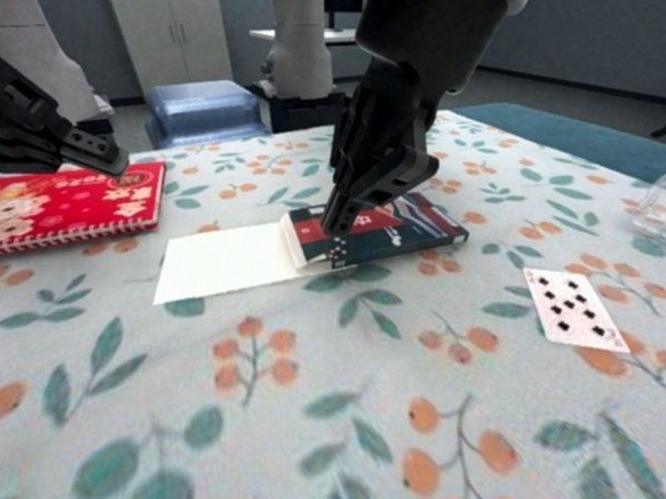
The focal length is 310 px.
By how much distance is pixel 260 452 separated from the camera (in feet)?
0.56

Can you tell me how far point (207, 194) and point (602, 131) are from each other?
769mm

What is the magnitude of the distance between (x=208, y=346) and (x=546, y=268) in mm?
305

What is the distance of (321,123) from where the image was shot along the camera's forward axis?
30.49 inches

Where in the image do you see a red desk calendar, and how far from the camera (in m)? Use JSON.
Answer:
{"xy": [35, 208], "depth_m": 0.349}

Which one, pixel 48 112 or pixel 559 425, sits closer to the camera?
pixel 559 425

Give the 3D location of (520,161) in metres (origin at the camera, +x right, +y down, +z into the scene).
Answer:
(0.307, -0.144, 0.493)

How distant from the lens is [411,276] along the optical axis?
28.1 cm

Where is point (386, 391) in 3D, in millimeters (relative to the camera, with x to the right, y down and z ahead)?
(35, 91, 197)

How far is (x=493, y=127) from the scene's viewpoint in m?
0.63

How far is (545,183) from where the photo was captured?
16.93 inches

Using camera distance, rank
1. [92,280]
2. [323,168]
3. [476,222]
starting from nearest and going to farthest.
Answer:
[92,280]
[476,222]
[323,168]

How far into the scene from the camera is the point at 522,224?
34.7 centimetres

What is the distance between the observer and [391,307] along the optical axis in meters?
0.25

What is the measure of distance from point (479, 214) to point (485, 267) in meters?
0.10

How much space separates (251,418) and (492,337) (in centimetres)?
17.6

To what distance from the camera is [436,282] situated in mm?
274

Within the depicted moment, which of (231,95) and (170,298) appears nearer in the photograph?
(170,298)
